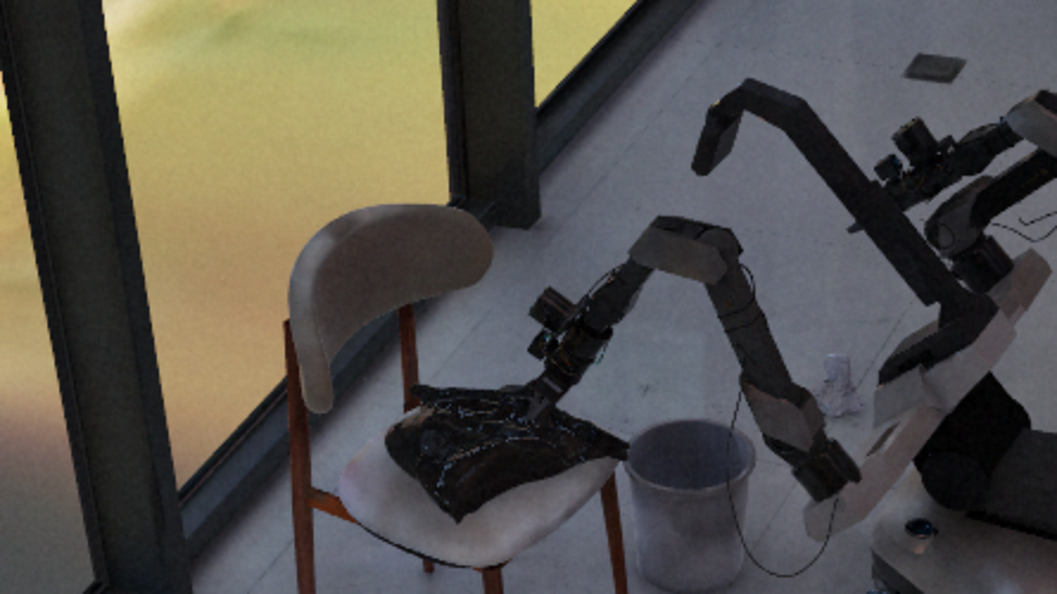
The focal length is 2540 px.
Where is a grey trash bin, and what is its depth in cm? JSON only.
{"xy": [701, 554], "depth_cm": 439.9}
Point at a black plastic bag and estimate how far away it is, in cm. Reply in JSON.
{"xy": [452, 450], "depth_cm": 400.5}
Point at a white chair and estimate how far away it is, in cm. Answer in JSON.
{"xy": [421, 241], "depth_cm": 407.6}
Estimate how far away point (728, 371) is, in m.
5.007
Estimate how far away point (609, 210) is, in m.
5.552
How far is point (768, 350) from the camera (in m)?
3.820
